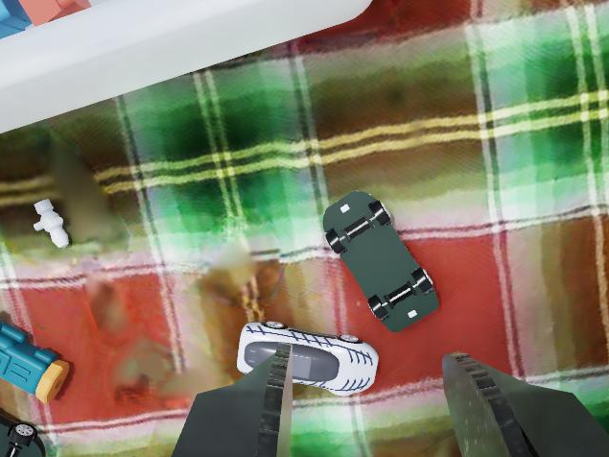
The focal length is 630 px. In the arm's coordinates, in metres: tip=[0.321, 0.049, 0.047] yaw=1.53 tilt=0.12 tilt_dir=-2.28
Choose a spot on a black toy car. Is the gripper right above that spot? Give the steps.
Black toy car: at (363, 231)
Where the gripper would land: (373, 257)
Gap right in the image ≈ -0.004 m
Gap up in the image ≈ 0.011 m
Image right, in the arm's axes = (cos(yaw), sin(yaw)) = (cos(1.53), sin(1.53)) = (0.041, 0.999)
Image up, in the arm's axes = (-sin(yaw), cos(yaw)) = (-0.999, 0.041)
Move = gap right × image right + gap up × image up = -0.004 × (0.041, 0.999) + 0.011 × (-0.999, 0.041) = (-0.011, -0.004) m
New position = tip + move = (0.321, 0.049) + (-0.011, -0.004) = (0.310, 0.045) m
Length of the move = √((-0.011)² + (-0.004)²) = 0.012 m
Lined up (within 0.02 m)? 0.012 < 0.02, so yes
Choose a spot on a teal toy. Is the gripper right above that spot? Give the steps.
Teal toy: at (23, 367)
Where the gripper would land: (373, 257)
Gap right in the image ≈ -0.164 m
Gap up in the image ≈ -0.054 m
Image right, in the arm's axes = (cos(yaw), sin(yaw)) = (cos(1.53), sin(1.53)) = (0.041, 0.999)
Image up, in the arm's axes = (-sin(yaw), cos(yaw)) = (-0.999, 0.041)
Move = gap right × image right + gap up × image up = -0.164 × (0.041, 0.999) + (-0.054) × (-0.999, 0.041) = (0.047, -0.166) m
New position = tip + move = (0.321, 0.049) + (0.047, -0.166) = (0.368, -0.117) m
Length of the move = √(0.047² + (-0.166)²) = 0.173 m
Lined up (within 0.02 m)? 0.173 ≥ 0.02, so no
